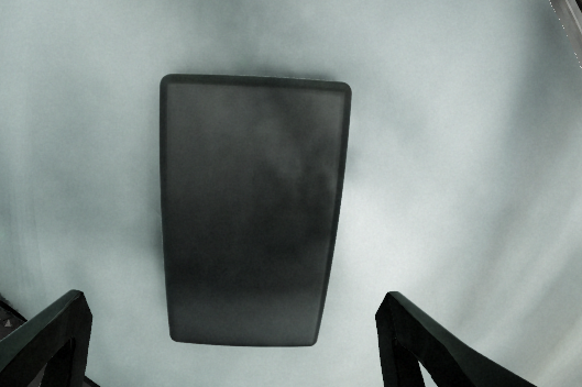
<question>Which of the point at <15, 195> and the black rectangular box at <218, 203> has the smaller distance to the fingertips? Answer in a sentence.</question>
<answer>Between the point at <15, 195> and the black rectangular box, the end effector is closest to the black rectangular box.</answer>
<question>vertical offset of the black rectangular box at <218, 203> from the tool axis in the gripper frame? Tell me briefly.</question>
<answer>Go 16 mm up.</answer>
